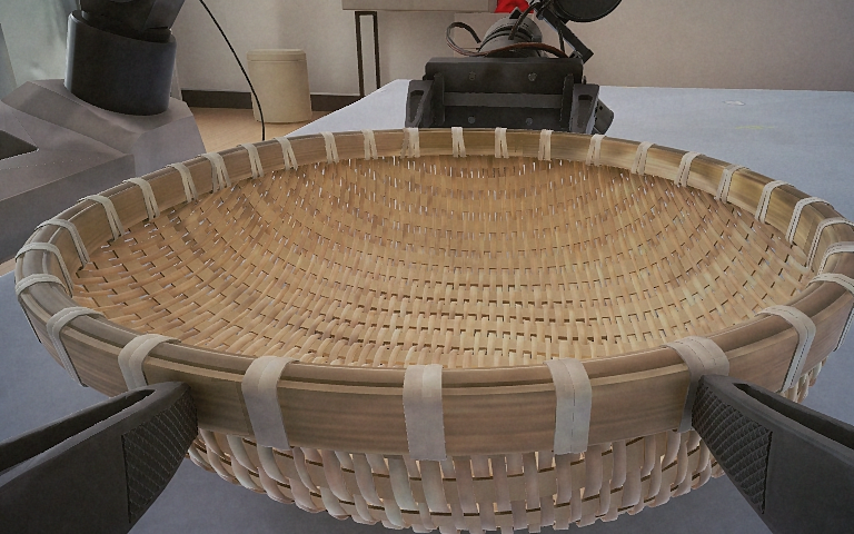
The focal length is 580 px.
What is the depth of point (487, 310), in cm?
28.8
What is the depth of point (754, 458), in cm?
8.7
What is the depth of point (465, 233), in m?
0.346
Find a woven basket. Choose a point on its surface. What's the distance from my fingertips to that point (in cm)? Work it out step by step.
Where the fingertips would meet: at (441, 403), depth ≈ 10.9 cm
Woven basket: at (484, 409), depth ≈ 10.0 cm
Forward = object depth − fingertip depth = 10.0 − 10.9 = -0.9 cm
Right of the fingertips ≈ 0.7 cm
Down from the fingertips ≈ -0.1 cm
Total distance = √(forward² + right² + down²) = √((-0.9)² + 0.7² + (-0.1)²) = 1.1 cm
